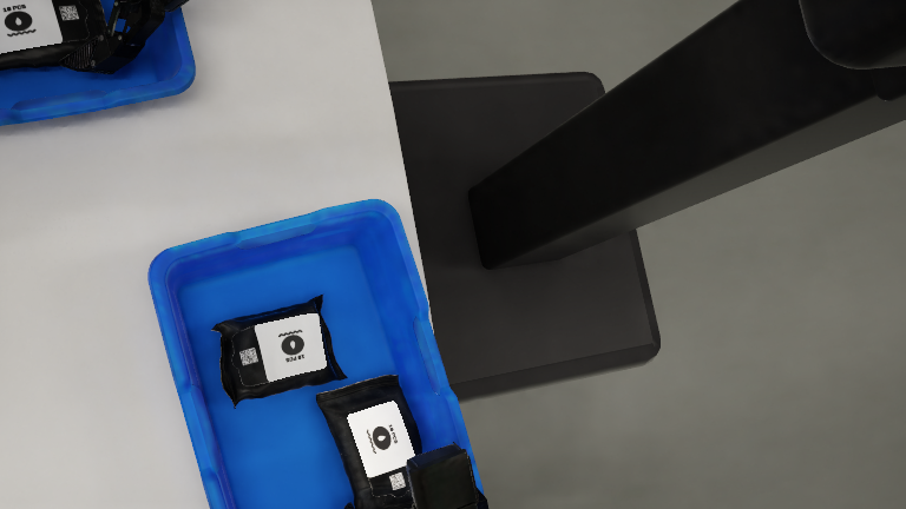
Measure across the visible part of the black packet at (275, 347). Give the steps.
Actual span ≈ 8.0 cm
Opposite edges: (266, 311), (287, 391)
Span in the image = sqrt((287 - 266)^2 + (391 - 311)^2) = 83 px
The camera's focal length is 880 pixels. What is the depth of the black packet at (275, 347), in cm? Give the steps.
Distance from the camera = focal length * actual span / span in the image = 880 * 8.0 / 83 = 84.8 cm
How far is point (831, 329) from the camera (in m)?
2.097
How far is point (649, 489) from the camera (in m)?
1.834
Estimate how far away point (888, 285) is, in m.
2.193
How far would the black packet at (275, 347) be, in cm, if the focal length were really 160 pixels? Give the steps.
Distance from the camera = focal length * actual span / span in the image = 160 * 8.0 / 83 = 15.4 cm
